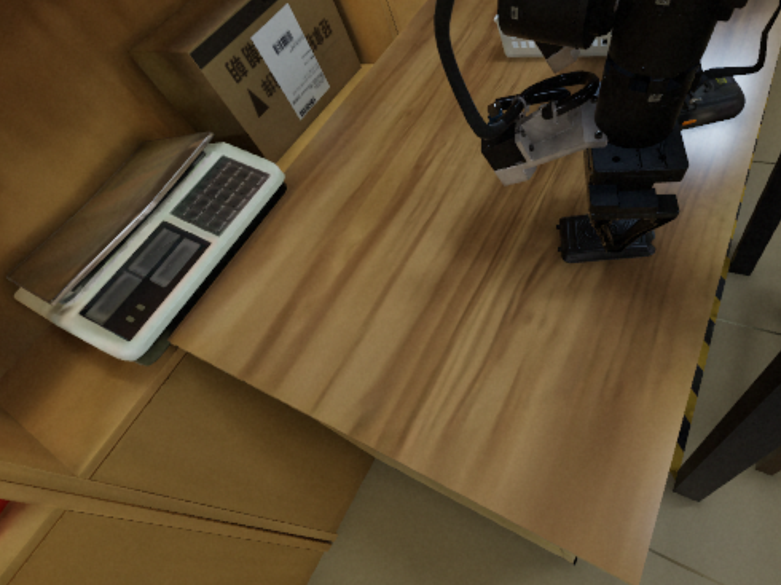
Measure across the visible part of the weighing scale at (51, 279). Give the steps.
Actual size: about 30.8 cm
Opposite edges: (30, 291), (192, 133)
Apparent size = sqrt((192 - 30)^2 + (291 - 133)^2) = 226 px
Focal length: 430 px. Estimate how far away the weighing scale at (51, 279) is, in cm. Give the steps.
Depth = focal length * actual size / apparent size = 430 * 30.8 / 226 = 58.6 cm
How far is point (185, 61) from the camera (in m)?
0.633
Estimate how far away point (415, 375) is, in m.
0.421
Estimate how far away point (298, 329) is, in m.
0.494
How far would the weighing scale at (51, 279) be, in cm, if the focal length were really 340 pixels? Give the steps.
Depth = focal length * actual size / apparent size = 340 * 30.8 / 226 = 46.3 cm
